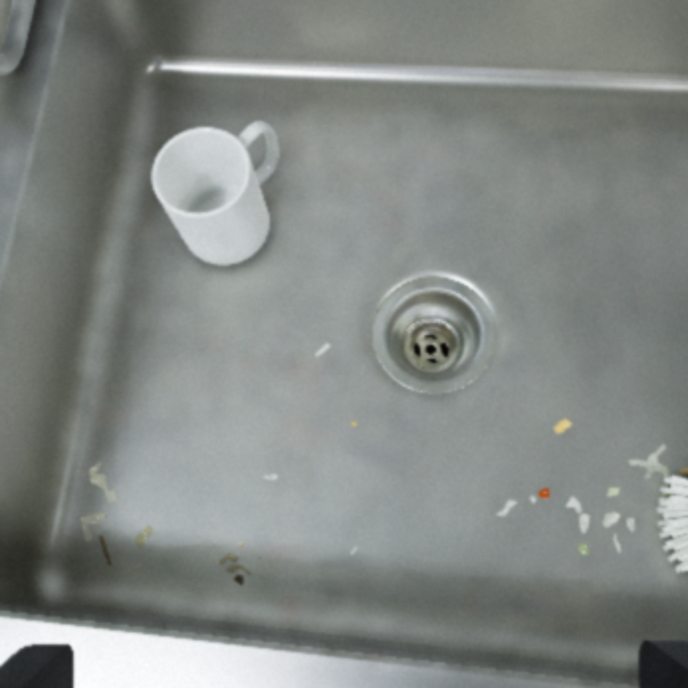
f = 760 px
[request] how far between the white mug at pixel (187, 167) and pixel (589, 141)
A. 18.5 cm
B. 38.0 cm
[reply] B
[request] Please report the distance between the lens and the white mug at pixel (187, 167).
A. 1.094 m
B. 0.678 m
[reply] B
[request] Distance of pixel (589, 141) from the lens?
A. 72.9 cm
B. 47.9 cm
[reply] A
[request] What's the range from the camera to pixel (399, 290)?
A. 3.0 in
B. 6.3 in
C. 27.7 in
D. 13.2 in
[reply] C
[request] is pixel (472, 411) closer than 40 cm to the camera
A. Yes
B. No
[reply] B
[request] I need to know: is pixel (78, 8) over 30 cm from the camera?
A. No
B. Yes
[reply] B
